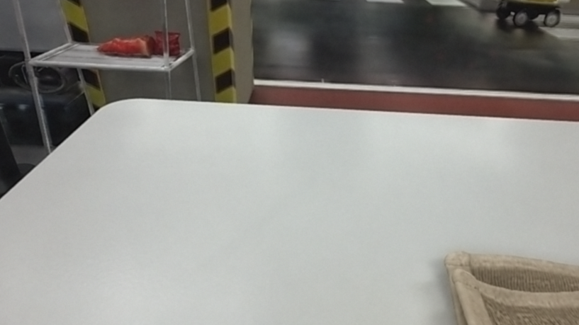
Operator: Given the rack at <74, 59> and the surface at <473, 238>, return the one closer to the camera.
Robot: surface at <473, 238>
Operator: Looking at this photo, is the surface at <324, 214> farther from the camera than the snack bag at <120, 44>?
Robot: No.
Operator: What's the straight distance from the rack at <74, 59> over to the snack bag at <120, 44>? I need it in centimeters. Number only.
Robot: 18.1
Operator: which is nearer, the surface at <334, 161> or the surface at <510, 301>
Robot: surface at <510, 301>
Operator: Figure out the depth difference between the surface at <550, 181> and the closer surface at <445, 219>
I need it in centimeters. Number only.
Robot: 5.2
